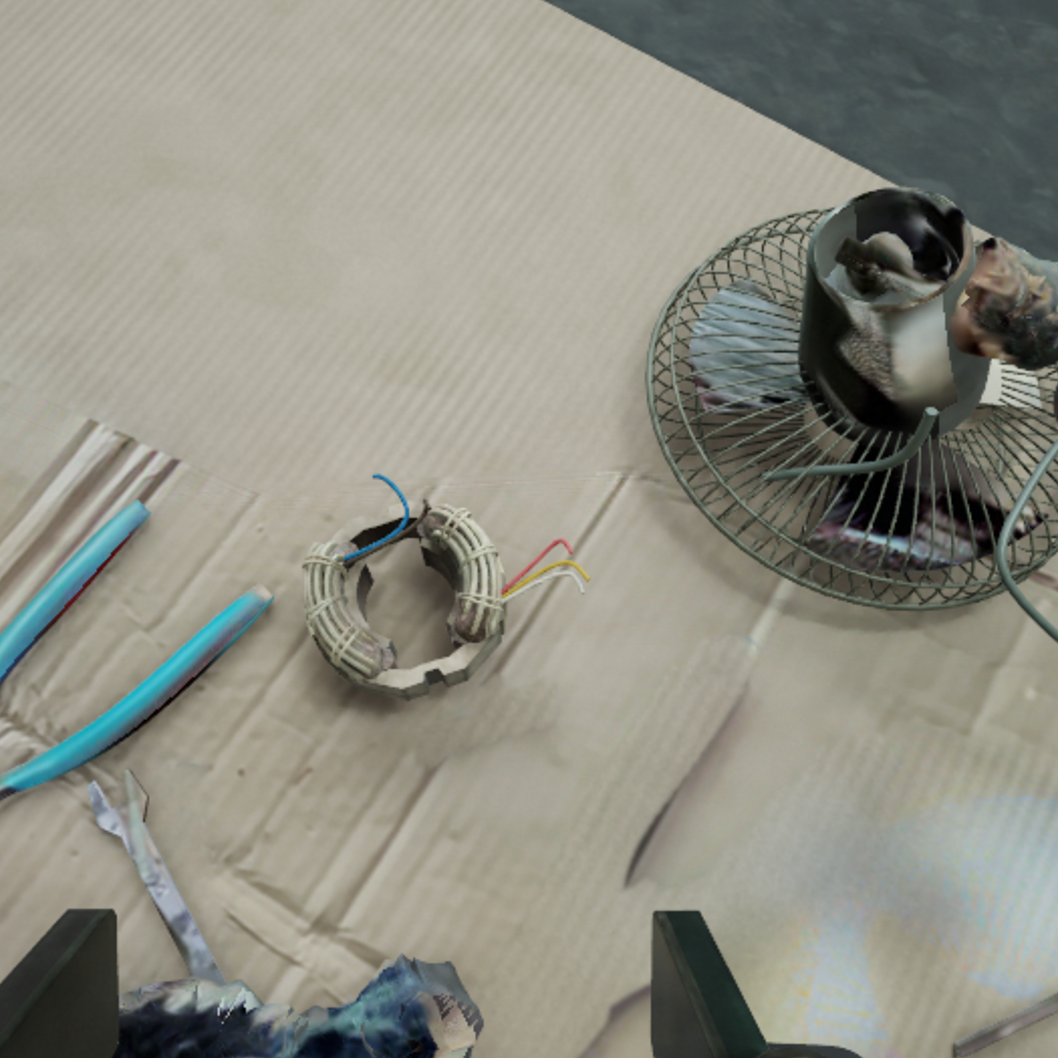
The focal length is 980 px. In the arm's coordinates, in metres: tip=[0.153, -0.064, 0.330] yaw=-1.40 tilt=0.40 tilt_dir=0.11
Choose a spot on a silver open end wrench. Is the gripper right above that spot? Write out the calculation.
Silver open end wrench: at (117, 817)
Spot straight below the gripper: (428, 877)
Gap right in the image ≈ -0.149 m
Gap up in the image ≈ 0.028 m
Image right, in the arm's axes = (cos(yaw), sin(yaw)) = (cos(-1.40), sin(-1.40)) = (0.170, -0.985)
Image up, in the arm's axes = (-sin(yaw), cos(yaw)) = (0.985, 0.170)
Move = gap right × image right + gap up × image up = -0.149 × (0.170, -0.985) + 0.028 × (0.985, 0.170) = (0.002, 0.152) m
Target = tip + move = (0.153, -0.064) + (0.002, 0.152) = (0.155, 0.088) m
Length of the move = √(0.002² + 0.152²) = 0.152 m
Lined up (within 0.02 m)? 0.152 ≥ 0.02, so no
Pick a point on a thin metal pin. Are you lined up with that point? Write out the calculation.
Thin metal pin: at (1052, 1000)
Spot straight below the gripper: (428, 877)
Gap right in the image ≈ 0.292 m
Gap up in the image ≈ -0.054 m
Image right, in the arm's axes = (cos(yaw), sin(yaw)) = (cos(-1.40), sin(-1.40)) = (0.170, -0.985)
Image up, in the arm's axes = (-sin(yaw), cos(yaw)) = (0.985, 0.170)
Move = gap right × image right + gap up × image up = 0.292 × (0.170, -0.985) + (-0.054) × (0.985, 0.170) = (-0.004, -0.297) m
Target = tip + move = (0.153, -0.064) + (-0.004, -0.297) = (0.149, -0.361) m
Length of the move = √((-0.004)² + (-0.297)²) = 0.297 m
Lined up (within 0.02 m)? 0.297 ≥ 0.02, so no
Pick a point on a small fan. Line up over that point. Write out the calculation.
Small fan: at (889, 289)
Spot straight below the gripper: (428, 877)
Gap right in the image ≈ 0.201 m
Gap up in the image ≈ 0.245 m
Image right, in the arm's axes = (cos(yaw), sin(yaw)) = (cos(-1.40), sin(-1.40)) = (0.170, -0.985)
Image up, in the arm's axes = (-sin(yaw), cos(yaw)) = (0.985, 0.170)
Move = gap right × image right + gap up × image up = 0.201 × (0.170, -0.985) + 0.245 × (0.985, 0.170) = (0.275, -0.156) m
Target = tip + move = (0.153, -0.064) + (0.275, -0.156) = (0.428, -0.220) m
Length of the move = √(0.275² + (-0.156)²) = 0.316 m
Lined up before the move (within 0.02 m)? 0.316 ≥ 0.02, so no
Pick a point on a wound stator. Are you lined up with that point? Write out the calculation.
Wound stator: at (476, 627)
Spot straight below the gripper: (428, 877)
Gap right in the image ≈ 0.021 m
Gap up in the image ≈ 0.110 m
Image right, in the arm's axes = (cos(yaw), sin(yaw)) = (cos(-1.40), sin(-1.40)) = (0.170, -0.985)
Image up, in the arm's axes = (-sin(yaw), cos(yaw)) = (0.985, 0.170)
Move = gap right × image right + gap up × image up = 0.021 × (0.170, -0.985) + 0.110 × (0.985, 0.170) = (0.112, -0.002) m
Target = tip + move = (0.153, -0.064) + (0.112, -0.002) = (0.265, -0.066) m
Length of the move = √(0.112² + (-0.002)²) = 0.112 m
Lined up (within 0.02 m)? 0.112 ≥ 0.02, so no
